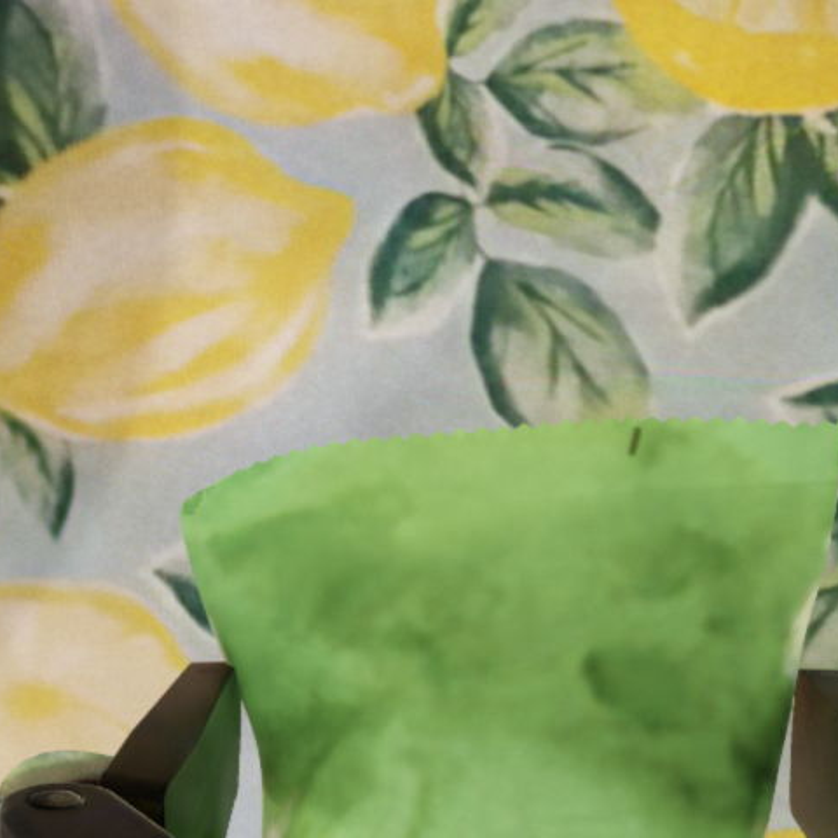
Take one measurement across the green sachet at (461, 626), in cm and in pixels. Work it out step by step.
Real span ≈ 8.0 cm
Edge pixels: (211, 626), (806, 626)
Apparent span = 806 - 211 = 595 px
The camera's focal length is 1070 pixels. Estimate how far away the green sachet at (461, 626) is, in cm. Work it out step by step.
Distance from the camera = focal length * real span / apparent span = 1070 * 8.0 / 595 = 14.4 cm
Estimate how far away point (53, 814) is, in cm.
10.2
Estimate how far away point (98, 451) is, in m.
0.24
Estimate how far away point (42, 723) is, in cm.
25.1
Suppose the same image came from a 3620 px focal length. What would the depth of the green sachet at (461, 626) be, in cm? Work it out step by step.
Distance from the camera = focal length * real span / apparent span = 3620 * 8.0 / 595 = 48.7 cm
